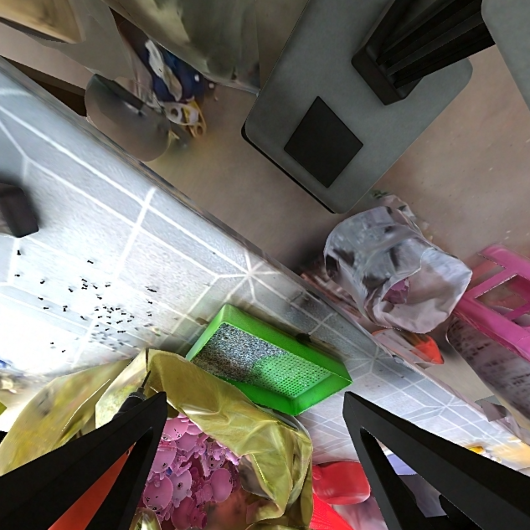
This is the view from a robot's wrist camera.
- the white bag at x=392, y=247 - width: 0.330 m
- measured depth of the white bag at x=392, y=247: 0.639 m
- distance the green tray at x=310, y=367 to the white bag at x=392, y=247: 0.540 m
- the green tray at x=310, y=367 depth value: 0.343 m
